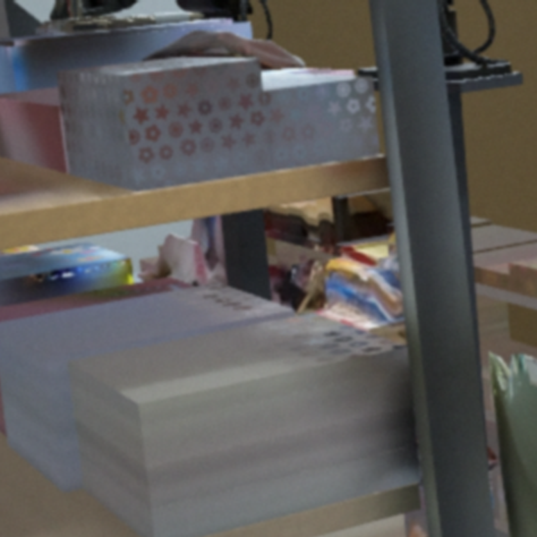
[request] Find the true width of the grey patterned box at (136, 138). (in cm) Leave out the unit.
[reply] 8.6
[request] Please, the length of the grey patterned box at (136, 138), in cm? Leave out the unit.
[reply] 22.9
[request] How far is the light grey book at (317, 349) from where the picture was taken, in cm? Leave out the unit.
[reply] 118.4
